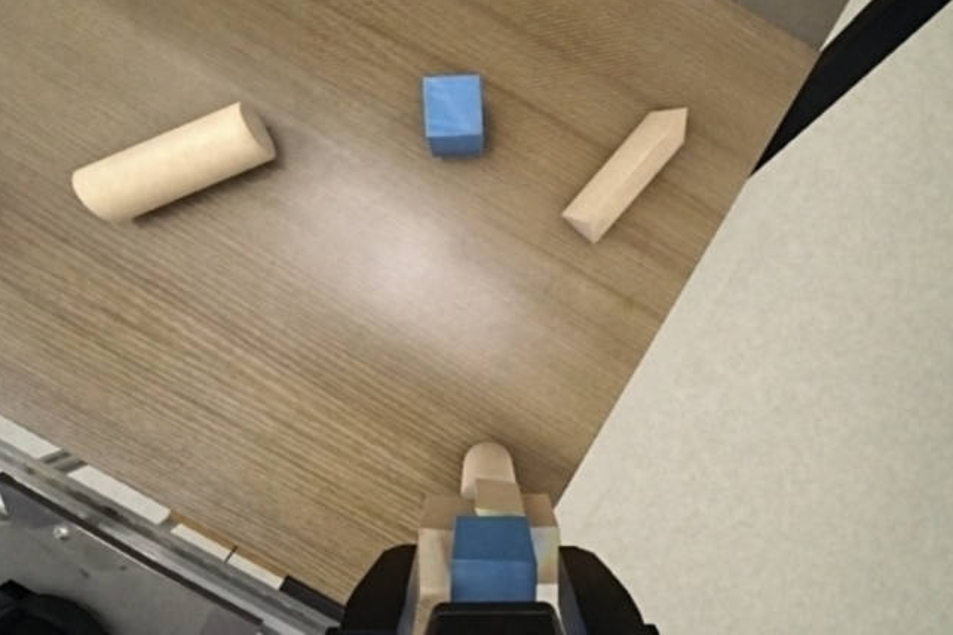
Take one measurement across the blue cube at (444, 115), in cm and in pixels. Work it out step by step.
Physical size: about 2.9 cm
Edges: (424, 117), (482, 114)
Apparent size = sqrt((482 - 424)^2 + (117 - 114)^2) = 58 px
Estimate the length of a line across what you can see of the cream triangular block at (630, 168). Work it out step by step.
Physical size: about 2.6 cm
Edges: (614, 154), (648, 183)
Apparent size = sqrt((648 - 614)^2 + (183 - 154)^2) = 45 px
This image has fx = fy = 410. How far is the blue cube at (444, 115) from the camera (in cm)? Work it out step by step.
Distance from the camera = focal length * physical size / apparent size = 410 * 2.9 / 58 = 20.5 cm
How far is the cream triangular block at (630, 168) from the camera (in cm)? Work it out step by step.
Distance from the camera = focal length * physical size / apparent size = 410 * 2.6 / 45 = 23.7 cm
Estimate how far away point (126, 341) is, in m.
0.247
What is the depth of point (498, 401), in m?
0.250
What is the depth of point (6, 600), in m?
0.242
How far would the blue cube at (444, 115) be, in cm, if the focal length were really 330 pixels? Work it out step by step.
Distance from the camera = focal length * physical size / apparent size = 330 * 2.9 / 58 = 16.5 cm
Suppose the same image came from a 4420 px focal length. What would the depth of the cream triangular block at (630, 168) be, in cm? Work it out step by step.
Distance from the camera = focal length * physical size / apparent size = 4420 * 2.6 / 45 = 255.4 cm
